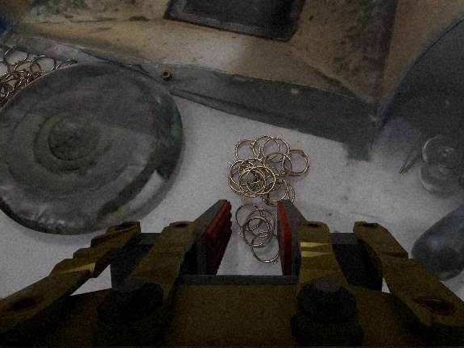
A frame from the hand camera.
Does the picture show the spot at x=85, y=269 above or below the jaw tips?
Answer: In the picture, the spot at x=85, y=269 is below the jaw tips.
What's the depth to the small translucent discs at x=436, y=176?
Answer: 0.170 m.
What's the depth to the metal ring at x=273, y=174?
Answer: 0.160 m.
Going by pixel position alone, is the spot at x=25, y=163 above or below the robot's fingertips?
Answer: The spot at x=25, y=163 appears above the robot's fingertips in the image.
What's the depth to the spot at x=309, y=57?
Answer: 0.244 m.
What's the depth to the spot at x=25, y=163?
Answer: 0.161 m.
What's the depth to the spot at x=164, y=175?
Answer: 0.165 m.
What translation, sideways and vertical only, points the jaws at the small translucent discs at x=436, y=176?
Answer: Shift it 0.122 m to the right and 0.024 m up.
